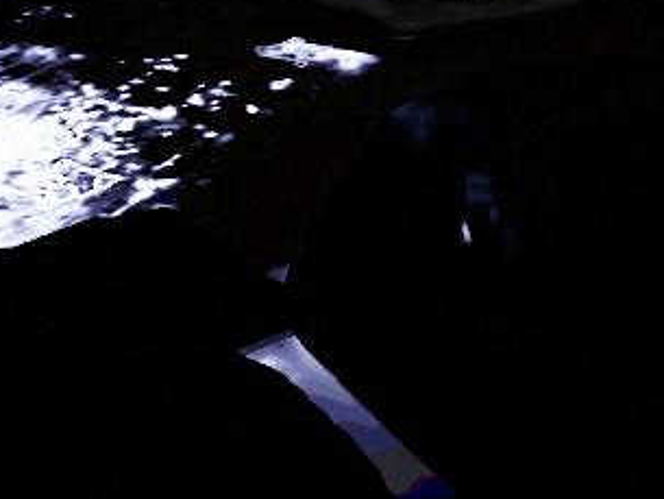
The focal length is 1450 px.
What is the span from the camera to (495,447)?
1.483ft

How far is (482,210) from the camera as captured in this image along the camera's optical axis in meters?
0.539

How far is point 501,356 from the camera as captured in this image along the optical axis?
47.2 centimetres

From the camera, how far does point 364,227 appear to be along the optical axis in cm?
59.1

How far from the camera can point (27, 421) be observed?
0.506 meters

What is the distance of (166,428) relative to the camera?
499mm

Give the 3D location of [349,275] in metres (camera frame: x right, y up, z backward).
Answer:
(0.007, -0.010, -0.571)

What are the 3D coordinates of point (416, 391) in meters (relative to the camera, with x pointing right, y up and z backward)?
(0.029, -0.049, -0.498)

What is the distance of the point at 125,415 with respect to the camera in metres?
0.507

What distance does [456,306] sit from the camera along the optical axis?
51.9 cm

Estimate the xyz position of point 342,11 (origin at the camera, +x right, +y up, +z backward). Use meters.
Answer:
(0.007, 0.155, -0.946)

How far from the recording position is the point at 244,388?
0.540 meters

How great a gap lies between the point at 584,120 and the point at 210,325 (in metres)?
0.177
